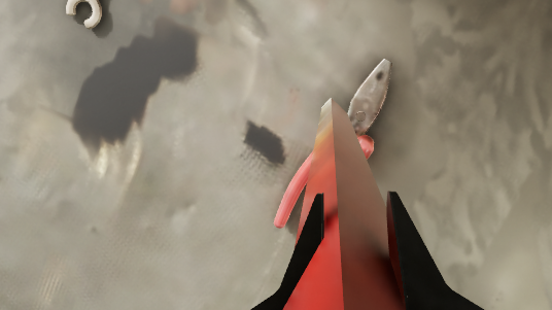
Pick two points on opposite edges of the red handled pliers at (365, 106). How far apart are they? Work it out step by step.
Actual size ~ 3.0 cm
Opposite edges: (350, 103), (380, 110)
Size in the image = sqrt((380 - 350)**2 + (110 - 103)**2) = 31 px
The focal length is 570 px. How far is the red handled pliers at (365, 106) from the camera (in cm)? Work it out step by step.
Depth = focal length * actual size / size in the image = 570 * 3.0 / 31 = 55.2 cm
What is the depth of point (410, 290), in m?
0.09
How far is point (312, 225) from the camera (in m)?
0.11
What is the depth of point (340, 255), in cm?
8.4
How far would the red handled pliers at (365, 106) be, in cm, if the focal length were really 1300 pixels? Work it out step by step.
Depth = focal length * actual size / size in the image = 1300 * 3.0 / 31 = 125.8 cm
